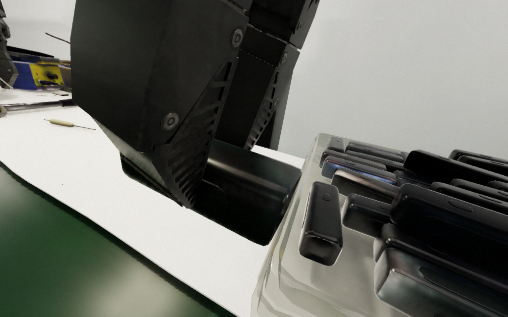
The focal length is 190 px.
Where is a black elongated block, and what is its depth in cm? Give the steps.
Pixel: (456, 215)
Edges: (446, 246), (465, 201)
Size in the image = sqrt((465 - 446)^2 + (246 - 201)^2) = 49 px
Physical size ≈ 3.8 cm
Distance from the camera = focal length * physical size / size in the image = 190 * 3.8 / 49 = 14.7 cm
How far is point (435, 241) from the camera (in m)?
0.15
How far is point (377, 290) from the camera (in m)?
0.14
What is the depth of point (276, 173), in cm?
7.8
